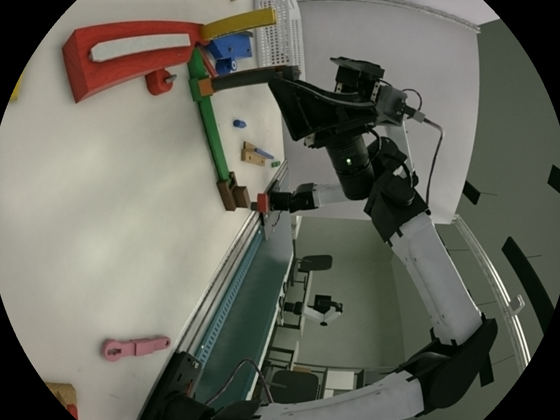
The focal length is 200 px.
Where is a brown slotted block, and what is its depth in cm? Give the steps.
Pixel: (236, 199)
Endpoints: (220, 196), (246, 187)
Size in pixels = √((246 − 220)² + (196 − 187)²) = 28 px
Physical size ≈ 5.2 cm
Distance from the camera = focal length × physical size ÷ size in pixels = 200 × 5.2 ÷ 28 = 37.1 cm
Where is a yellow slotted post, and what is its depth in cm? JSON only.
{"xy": [220, 27], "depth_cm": 17.6}
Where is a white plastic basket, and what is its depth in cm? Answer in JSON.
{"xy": [262, 56], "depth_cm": 44.6}
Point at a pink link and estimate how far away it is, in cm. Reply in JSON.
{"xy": [158, 344], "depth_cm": 18.4}
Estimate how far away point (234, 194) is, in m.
0.37
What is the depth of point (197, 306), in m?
0.30
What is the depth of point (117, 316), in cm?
14.2
